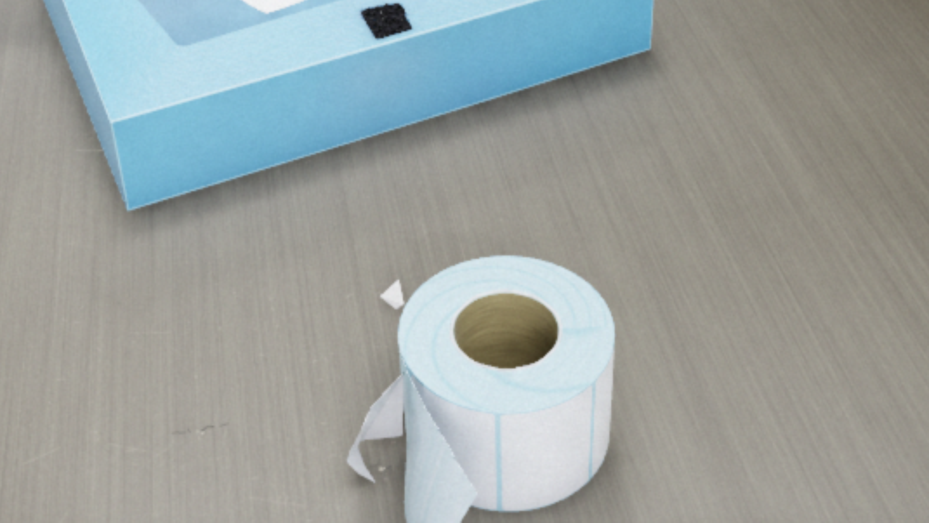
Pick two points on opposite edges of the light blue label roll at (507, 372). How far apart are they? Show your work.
Actual span ≈ 10.4 cm
Endpoints: (503, 255), (513, 510)
Apparent span = √((513 - 503)² + (510 - 255)²) = 255 px
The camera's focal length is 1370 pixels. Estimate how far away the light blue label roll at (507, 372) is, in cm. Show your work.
Depth = focal length × actual span / apparent span = 1370 × 10.4 / 255 = 55.9 cm
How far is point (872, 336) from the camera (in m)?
0.617
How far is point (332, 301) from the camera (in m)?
0.655
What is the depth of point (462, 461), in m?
0.540
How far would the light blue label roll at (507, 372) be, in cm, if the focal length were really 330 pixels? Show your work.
Depth = focal length × actual span / apparent span = 330 × 10.4 / 255 = 13.5 cm
